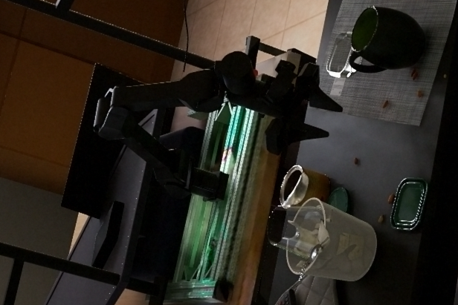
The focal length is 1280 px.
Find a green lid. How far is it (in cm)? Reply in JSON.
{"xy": [408, 199], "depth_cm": 217.2}
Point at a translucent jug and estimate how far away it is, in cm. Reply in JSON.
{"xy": [346, 232], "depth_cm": 218.0}
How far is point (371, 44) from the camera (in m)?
2.224
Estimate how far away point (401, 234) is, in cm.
216.7
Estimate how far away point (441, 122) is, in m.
2.158
